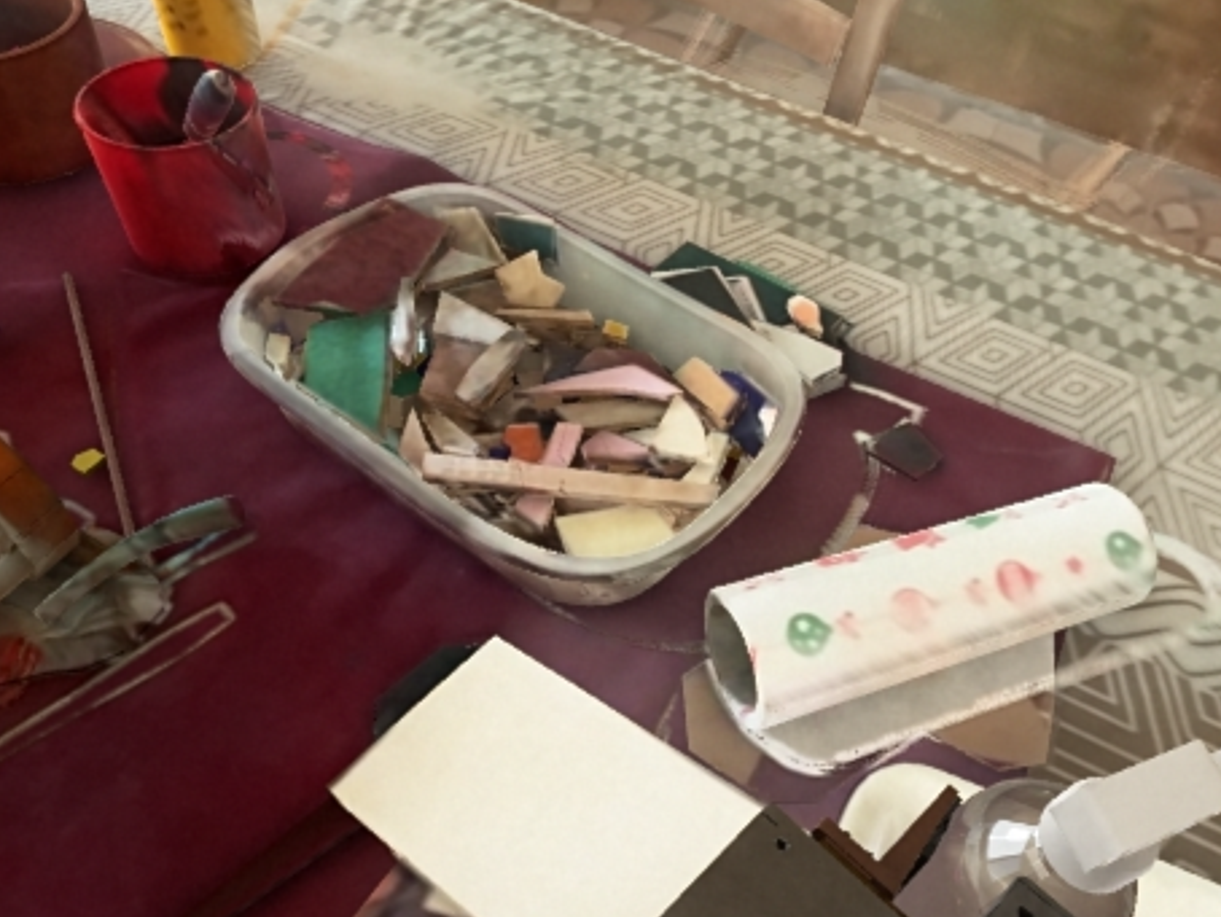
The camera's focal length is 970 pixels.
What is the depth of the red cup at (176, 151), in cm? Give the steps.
Physical size ≈ 12.9 cm
Edge pixels: (155, 56), (204, 276)
Size in pixels = √((204 − 155)² + (276 − 56)²) = 225 px
Distance = focal length × physical size / size in pixels = 970 × 12.9 / 225 = 55.6 cm
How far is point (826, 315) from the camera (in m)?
0.624
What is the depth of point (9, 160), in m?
0.606
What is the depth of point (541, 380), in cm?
55.0
